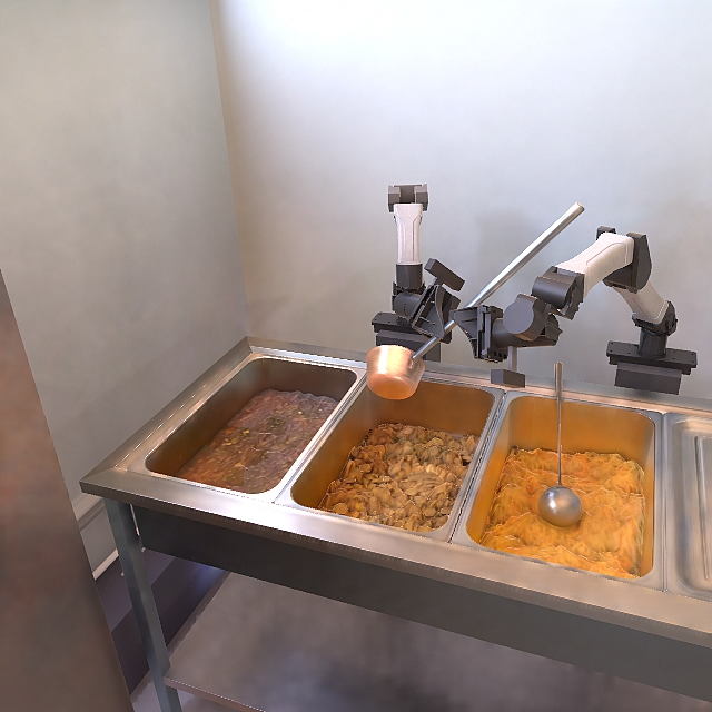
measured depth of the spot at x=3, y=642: 0.70 m
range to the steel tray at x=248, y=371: 1.76 m
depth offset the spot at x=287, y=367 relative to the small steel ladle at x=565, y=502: 0.44 m
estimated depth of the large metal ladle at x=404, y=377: 1.37 m
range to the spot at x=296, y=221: 2.17 m
